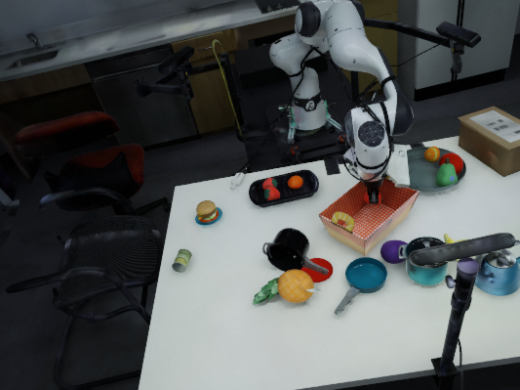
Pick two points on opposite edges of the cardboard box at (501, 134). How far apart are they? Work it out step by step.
True size ~ 19.9 cm
Endpoints: (486, 165), (512, 116)
Size in the image = sqrt((512 - 486)**2 + (165 - 116)**2) = 55 px
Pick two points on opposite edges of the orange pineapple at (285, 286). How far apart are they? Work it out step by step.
True size ~ 7.7 cm
Endpoints: (285, 271), (286, 300)
Size in the image = sqrt((286 - 285)**2 + (300 - 271)**2) = 29 px
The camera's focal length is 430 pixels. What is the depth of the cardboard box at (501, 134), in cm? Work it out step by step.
Distance = focal length * true size / size in the image = 430 * 19.9 / 55 = 155.6 cm
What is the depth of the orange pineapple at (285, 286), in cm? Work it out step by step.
Distance = focal length * true size / size in the image = 430 * 7.7 / 29 = 114.2 cm
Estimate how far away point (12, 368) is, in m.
2.118
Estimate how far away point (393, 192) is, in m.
1.381
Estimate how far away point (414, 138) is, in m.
3.066
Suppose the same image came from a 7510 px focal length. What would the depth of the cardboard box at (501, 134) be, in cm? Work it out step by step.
Distance = focal length * true size / size in the image = 7510 * 19.9 / 55 = 2717.3 cm
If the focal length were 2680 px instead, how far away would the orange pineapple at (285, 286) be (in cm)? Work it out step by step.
Distance = focal length * true size / size in the image = 2680 * 7.7 / 29 = 711.6 cm
